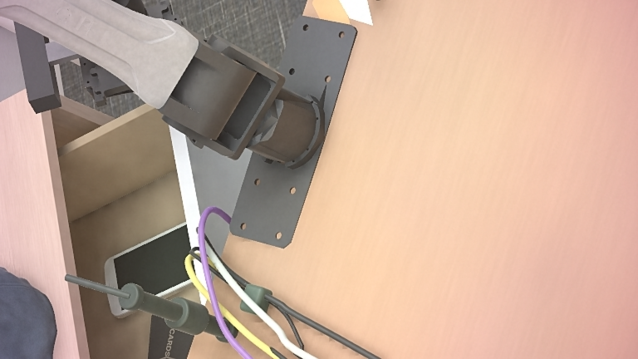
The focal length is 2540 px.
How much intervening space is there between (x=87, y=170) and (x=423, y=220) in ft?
1.977

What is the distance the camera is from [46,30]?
2.009 metres

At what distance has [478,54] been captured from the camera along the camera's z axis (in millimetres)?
2077

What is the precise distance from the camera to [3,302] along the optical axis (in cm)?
238.7

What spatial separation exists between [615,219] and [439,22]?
25.9 cm

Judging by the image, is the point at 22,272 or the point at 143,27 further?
the point at 22,272

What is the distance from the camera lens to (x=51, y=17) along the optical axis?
6.576 feet

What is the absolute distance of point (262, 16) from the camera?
3.249m

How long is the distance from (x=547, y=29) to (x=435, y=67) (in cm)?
10.9

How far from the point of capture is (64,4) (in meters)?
2.005

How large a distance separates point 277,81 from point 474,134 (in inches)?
6.77

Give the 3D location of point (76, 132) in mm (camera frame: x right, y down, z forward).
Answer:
(-246, -48, 2578)

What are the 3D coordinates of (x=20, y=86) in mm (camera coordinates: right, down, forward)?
(-395, -124, 3355)

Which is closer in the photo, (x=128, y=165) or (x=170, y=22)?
(x=170, y=22)

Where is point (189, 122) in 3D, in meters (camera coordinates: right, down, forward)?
(-0.106, -0.047, 2.074)

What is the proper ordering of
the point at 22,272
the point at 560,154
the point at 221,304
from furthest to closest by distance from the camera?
1. the point at 22,272
2. the point at 221,304
3. the point at 560,154

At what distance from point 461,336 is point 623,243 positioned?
0.516ft

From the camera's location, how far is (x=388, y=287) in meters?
2.068

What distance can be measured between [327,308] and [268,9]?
3.911 ft

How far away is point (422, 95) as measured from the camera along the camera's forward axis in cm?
210.1

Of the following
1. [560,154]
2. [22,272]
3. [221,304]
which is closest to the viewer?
[560,154]

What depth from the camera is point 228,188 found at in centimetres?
243.1

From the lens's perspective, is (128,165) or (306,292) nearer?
(306,292)
